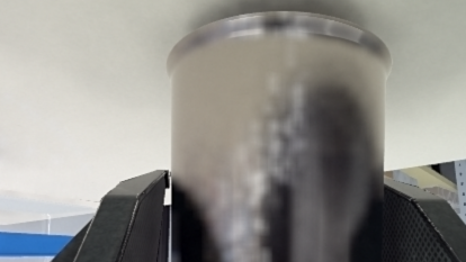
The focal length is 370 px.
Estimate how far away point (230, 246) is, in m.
0.07
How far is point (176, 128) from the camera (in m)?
0.09
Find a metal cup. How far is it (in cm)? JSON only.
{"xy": [314, 214], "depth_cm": 7.1}
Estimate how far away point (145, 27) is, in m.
0.10
